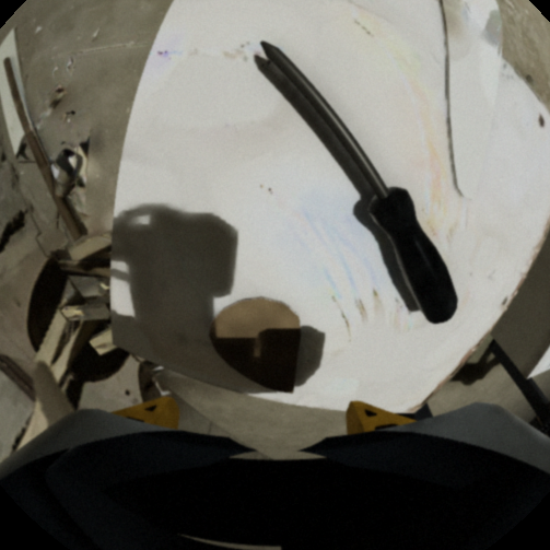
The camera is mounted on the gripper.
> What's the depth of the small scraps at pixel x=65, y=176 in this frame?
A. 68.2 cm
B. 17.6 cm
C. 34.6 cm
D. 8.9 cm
C
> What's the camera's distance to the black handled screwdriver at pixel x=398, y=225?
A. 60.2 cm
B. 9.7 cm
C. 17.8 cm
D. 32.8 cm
B
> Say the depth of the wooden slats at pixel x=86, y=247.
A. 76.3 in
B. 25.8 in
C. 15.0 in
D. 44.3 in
C
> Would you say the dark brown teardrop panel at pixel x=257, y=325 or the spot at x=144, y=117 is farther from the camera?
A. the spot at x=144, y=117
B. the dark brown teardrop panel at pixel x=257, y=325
B
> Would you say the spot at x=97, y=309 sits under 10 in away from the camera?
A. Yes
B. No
B
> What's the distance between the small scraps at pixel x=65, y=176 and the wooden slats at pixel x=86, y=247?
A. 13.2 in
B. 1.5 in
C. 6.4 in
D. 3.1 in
C
